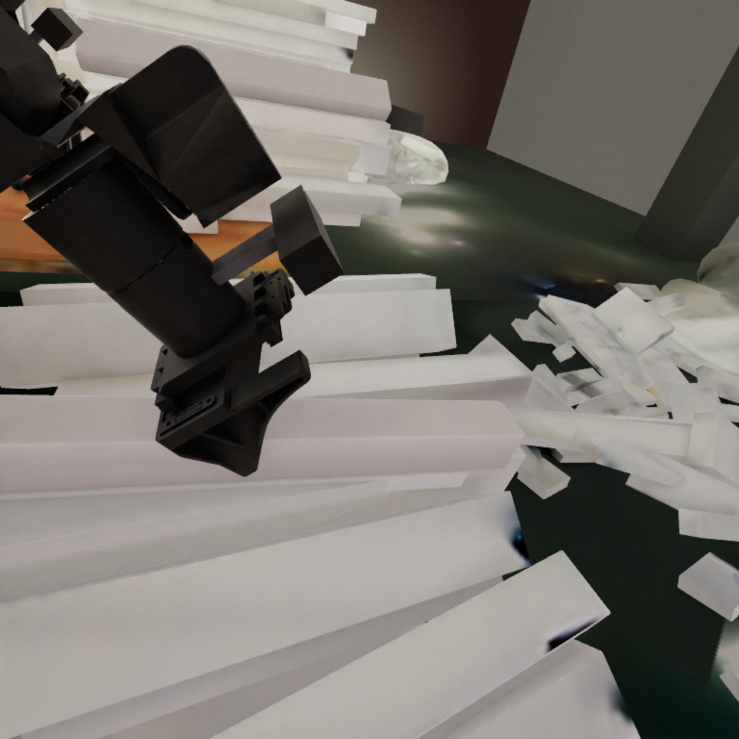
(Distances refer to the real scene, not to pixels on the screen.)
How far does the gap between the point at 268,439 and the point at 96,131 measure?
21.7 centimetres

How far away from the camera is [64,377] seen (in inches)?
15.79

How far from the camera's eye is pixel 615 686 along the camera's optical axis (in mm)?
354

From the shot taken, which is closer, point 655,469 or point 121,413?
point 121,413

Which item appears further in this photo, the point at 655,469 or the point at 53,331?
the point at 655,469

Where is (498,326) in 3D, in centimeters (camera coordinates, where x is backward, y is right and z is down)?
(-198.7, 61.7, -20.4)

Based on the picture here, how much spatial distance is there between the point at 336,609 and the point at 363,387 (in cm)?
20.1

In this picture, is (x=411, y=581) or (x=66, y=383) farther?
(x=66, y=383)

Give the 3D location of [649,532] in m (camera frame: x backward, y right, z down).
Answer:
(-1.137, 0.765, 0.445)

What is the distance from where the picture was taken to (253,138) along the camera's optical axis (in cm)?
19.6

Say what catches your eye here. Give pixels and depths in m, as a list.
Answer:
- thick foam bar [456,652]: 0.325 m

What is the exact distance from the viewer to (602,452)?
0.785m

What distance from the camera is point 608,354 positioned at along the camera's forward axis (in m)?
1.401

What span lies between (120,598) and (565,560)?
361 millimetres

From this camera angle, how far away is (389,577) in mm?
352

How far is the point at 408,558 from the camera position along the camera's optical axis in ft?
1.192

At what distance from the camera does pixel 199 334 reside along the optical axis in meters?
0.248

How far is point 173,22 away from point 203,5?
61 millimetres
